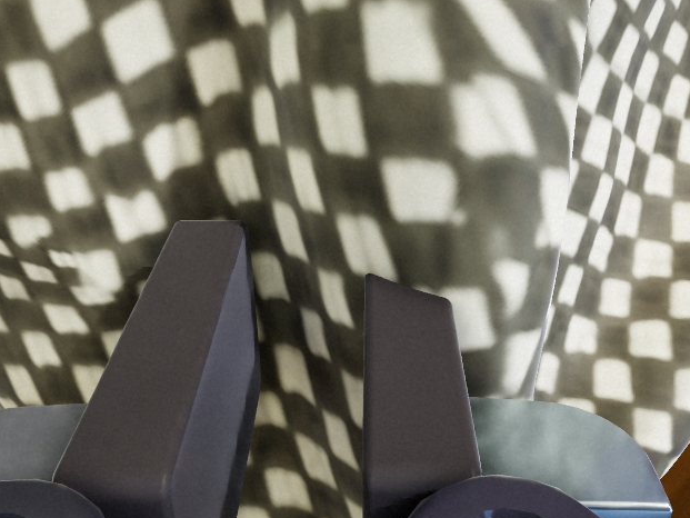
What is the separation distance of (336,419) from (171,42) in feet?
0.138

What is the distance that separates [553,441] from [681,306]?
7.4 centimetres

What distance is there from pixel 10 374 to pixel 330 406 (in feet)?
0.155

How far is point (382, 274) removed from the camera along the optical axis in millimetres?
65

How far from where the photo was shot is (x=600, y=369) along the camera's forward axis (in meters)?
0.113

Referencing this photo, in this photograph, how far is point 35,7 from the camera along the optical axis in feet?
0.252

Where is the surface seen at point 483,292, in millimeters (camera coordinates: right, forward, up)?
(11, 61, -3)

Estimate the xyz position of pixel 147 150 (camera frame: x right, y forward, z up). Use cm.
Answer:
(-2.1, 8.1, 1.1)

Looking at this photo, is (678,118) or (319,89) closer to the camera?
(319,89)

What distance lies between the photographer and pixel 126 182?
8.2cm

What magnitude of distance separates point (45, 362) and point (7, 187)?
0.94 inches

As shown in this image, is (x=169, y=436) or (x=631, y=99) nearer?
(x=169, y=436)

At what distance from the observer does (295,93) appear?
66 mm

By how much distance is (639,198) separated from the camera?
0.395ft

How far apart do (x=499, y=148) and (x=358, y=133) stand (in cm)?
1.2

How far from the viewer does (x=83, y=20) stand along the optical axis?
7.6 cm

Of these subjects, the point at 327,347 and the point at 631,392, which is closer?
the point at 327,347

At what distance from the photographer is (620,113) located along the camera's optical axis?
110 mm

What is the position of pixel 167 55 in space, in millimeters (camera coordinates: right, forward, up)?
(-18, 77, 20)

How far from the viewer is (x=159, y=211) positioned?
0.272 ft

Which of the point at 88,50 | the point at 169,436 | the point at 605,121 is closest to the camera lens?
the point at 169,436

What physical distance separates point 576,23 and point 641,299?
7.2cm

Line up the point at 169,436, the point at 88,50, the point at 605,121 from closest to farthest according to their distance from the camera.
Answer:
the point at 169,436, the point at 88,50, the point at 605,121
